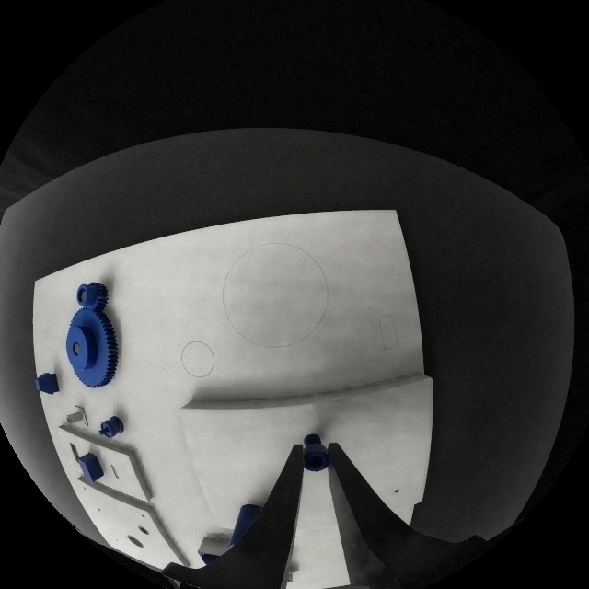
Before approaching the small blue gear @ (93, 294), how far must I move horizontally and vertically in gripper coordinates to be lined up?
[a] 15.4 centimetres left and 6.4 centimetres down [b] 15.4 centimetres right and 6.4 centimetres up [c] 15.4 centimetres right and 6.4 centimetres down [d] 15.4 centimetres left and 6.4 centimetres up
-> d
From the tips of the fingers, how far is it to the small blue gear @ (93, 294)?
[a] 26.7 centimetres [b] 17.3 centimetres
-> b
